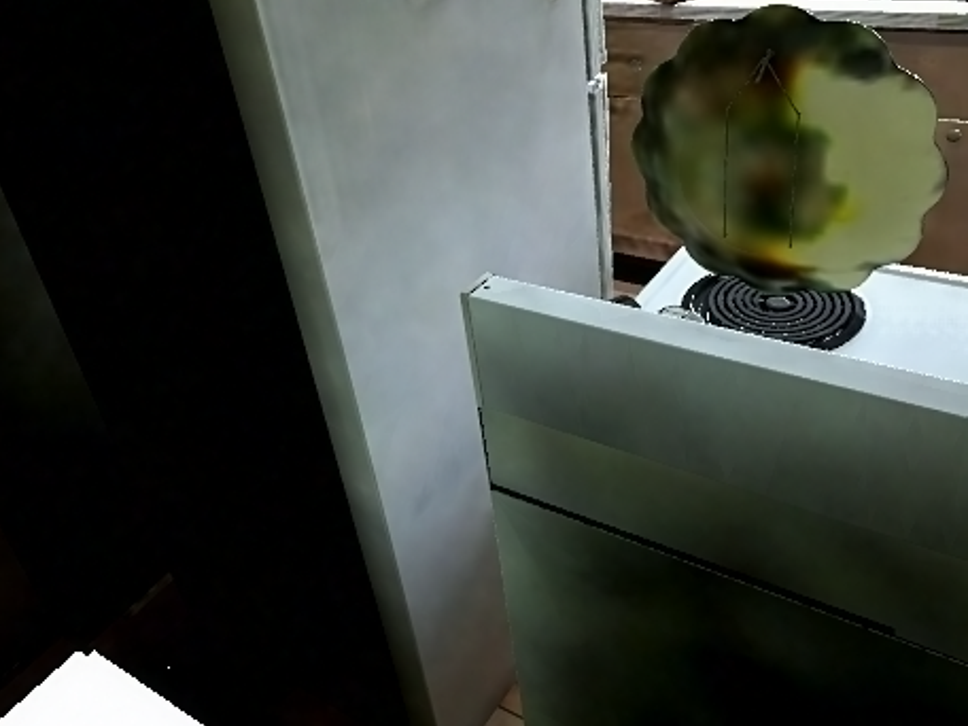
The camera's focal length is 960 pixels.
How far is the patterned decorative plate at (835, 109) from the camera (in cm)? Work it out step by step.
Physical span ≈ 21.6 cm
Edges: (683, 40), (896, 263)
Span in pixels = √((896 - 683)² + (263 - 40)²) = 308 px
Depth = focal length · physical span / span in pixels = 960 · 21.6 / 308 = 67.3 cm
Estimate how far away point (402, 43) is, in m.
1.202
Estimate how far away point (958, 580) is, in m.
0.850
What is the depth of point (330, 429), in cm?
136.5
